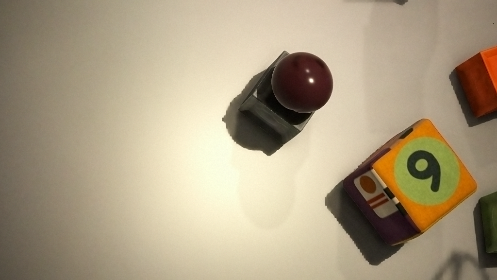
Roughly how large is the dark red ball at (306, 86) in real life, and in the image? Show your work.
True size ≈ 5.3 cm
Edge pixels: (280, 60), (324, 104)
Apparent size = √((324 - 280)² + (104 - 60)²) = 62 px
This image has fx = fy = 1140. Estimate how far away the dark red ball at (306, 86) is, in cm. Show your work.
Depth = focal length · true size / apparent size = 1140 · 5.3 / 62 = 97.5 cm
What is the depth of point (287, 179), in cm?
104.5
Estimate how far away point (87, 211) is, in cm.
98.7
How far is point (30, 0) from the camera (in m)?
1.015
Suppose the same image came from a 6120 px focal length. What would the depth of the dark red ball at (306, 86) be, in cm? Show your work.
Depth = focal length · true size / apparent size = 6120 · 5.3 / 62 = 523.2 cm
